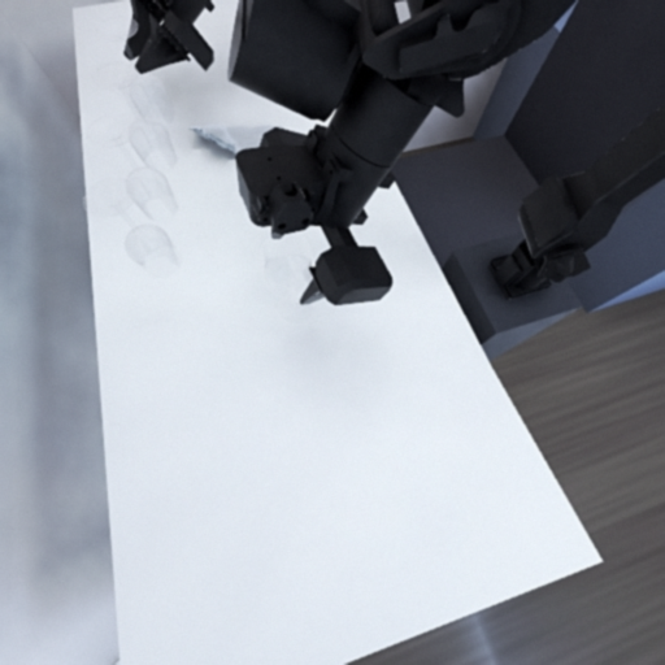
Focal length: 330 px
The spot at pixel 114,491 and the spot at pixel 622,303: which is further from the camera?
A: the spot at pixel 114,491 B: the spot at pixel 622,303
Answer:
B
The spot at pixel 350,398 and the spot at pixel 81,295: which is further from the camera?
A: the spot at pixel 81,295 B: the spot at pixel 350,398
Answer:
A
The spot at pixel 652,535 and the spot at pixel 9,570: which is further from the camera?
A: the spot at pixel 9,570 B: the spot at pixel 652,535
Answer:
B
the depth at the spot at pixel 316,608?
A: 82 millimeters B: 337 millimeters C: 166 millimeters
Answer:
B
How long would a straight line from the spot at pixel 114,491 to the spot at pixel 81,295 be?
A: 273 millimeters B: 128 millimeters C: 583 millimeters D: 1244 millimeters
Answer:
C
